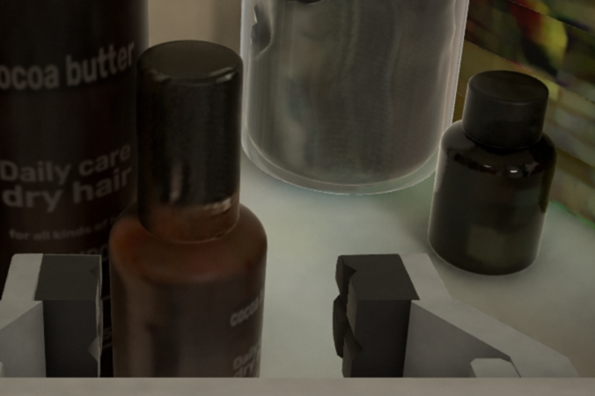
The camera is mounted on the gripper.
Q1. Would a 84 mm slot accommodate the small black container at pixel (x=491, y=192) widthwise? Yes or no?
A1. Yes.

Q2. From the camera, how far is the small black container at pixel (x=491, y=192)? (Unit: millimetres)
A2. From the viewpoint of this photo, the small black container at pixel (x=491, y=192) is 406 mm away.

